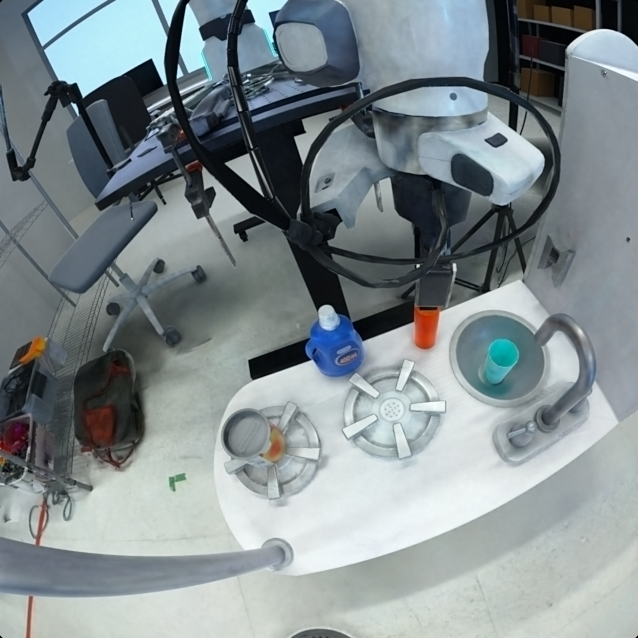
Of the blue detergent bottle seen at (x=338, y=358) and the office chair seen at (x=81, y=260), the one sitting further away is the office chair.
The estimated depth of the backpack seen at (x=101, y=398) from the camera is 0.96 m.
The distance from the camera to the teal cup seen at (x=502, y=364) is 0.44 m.
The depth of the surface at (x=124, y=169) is 0.43 m.
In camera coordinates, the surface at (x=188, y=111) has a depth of 0.41 m.
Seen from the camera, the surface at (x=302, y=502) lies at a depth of 0.35 m.
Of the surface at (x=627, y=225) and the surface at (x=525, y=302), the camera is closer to the surface at (x=627, y=225).
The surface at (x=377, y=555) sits 0.29 m from the camera.
